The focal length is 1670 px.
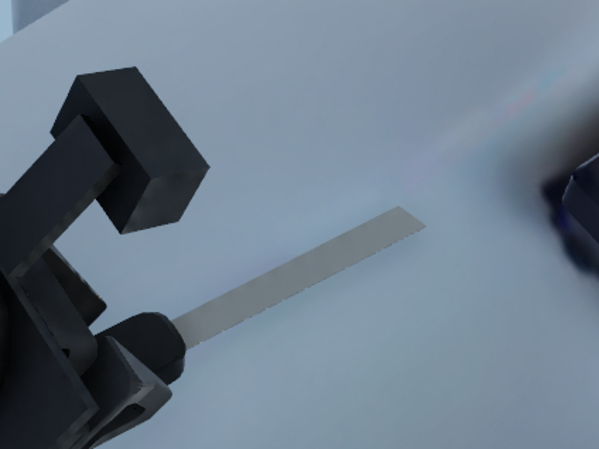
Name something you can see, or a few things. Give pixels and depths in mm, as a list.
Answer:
- knife (164, 355): 592 mm

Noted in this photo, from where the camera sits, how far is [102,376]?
0.52m

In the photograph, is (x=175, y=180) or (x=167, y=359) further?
(x=167, y=359)

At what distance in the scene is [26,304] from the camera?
50.1 cm

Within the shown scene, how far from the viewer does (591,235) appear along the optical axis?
659 mm

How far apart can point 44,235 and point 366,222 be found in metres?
0.19

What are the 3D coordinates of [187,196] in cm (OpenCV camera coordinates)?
(-3.3, -0.8, 48.7)

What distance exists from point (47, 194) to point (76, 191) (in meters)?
0.01

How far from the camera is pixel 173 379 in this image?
1.977ft

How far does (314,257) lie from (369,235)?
2.4cm

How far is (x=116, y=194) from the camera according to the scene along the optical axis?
479 millimetres

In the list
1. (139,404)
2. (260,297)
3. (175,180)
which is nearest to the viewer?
(175,180)

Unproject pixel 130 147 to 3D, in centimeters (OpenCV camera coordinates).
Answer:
(-4.8, -2.2, 47.1)

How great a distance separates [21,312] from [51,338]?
12 mm

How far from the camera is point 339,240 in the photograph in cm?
63.5

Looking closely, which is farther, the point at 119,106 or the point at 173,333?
the point at 173,333

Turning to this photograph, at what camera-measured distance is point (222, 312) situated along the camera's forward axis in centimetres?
61.3

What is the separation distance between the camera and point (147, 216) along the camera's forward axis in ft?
1.58
